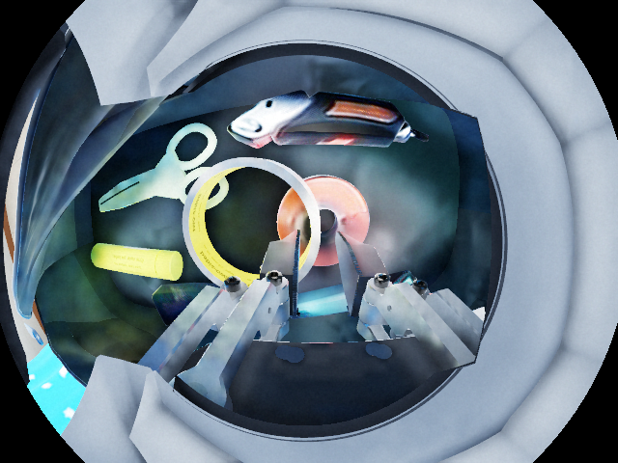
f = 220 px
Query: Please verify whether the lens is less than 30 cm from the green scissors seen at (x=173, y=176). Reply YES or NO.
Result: YES
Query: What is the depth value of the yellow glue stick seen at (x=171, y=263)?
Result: I'd estimate 15.2 cm.
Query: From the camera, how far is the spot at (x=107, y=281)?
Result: I'd estimate 16.7 cm.
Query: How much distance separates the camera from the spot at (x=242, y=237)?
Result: Close to 17.3 cm.
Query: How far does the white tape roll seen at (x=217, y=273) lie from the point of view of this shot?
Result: 15.0 cm, roughly.
